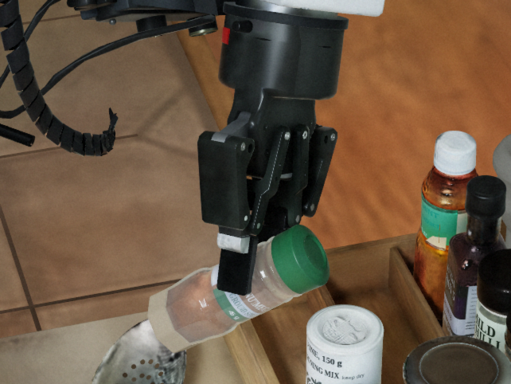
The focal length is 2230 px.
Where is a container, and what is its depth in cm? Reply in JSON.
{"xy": [193, 307], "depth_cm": 139.0}
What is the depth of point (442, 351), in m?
1.313
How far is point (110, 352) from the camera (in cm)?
156.8
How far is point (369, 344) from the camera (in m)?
1.439
